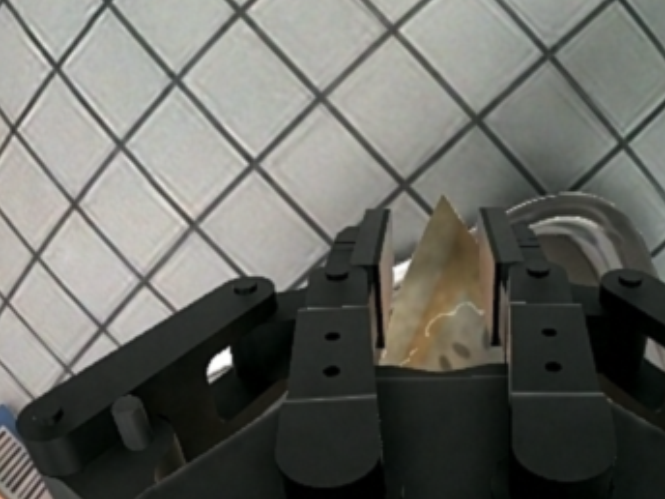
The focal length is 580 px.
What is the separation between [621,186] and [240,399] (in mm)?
175

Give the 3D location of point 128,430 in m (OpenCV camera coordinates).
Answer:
(-0.032, 0.028, 0.083)

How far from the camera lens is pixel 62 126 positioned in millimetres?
236

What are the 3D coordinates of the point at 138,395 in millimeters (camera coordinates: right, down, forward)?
(-32, 24, 88)

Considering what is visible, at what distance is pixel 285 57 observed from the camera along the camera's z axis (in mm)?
214

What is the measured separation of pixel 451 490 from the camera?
65 millimetres

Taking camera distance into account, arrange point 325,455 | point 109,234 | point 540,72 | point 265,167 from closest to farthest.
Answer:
point 325,455
point 540,72
point 265,167
point 109,234

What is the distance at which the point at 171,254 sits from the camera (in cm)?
24.7

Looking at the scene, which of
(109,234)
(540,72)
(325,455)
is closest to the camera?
(325,455)

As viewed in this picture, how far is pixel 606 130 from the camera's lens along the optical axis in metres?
0.20

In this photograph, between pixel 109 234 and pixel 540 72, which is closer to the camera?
pixel 540 72

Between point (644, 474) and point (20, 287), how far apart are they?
0.29 metres

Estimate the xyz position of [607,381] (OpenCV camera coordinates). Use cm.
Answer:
(5.5, 2.8, 10.6)

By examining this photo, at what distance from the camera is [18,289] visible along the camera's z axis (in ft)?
0.88

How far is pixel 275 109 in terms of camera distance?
0.22m

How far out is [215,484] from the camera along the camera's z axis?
0.228 ft

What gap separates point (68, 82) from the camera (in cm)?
23.0

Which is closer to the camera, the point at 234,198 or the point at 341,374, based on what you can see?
the point at 341,374

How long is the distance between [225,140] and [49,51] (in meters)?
0.09

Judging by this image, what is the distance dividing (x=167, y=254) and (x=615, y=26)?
0.21 m

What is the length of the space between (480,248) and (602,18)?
4.59 inches

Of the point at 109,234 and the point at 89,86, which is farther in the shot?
the point at 109,234

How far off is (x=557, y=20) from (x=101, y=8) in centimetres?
18.8
